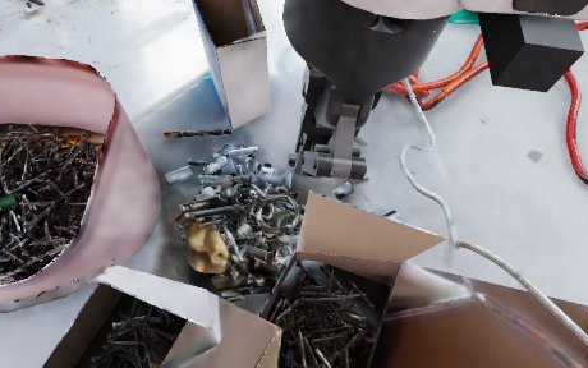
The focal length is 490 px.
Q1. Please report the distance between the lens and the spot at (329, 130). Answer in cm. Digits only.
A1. 29

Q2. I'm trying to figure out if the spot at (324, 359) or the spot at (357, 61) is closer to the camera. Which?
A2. spot at (357, 61)

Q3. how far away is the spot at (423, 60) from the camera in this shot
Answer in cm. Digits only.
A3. 23

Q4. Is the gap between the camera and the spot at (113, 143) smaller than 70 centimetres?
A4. yes

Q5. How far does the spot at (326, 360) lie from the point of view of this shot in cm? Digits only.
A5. 24

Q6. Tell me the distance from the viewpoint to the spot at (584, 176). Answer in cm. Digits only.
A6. 34

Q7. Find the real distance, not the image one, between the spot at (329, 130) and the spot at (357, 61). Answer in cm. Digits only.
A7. 8

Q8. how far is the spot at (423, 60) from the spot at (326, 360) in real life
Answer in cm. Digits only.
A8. 15

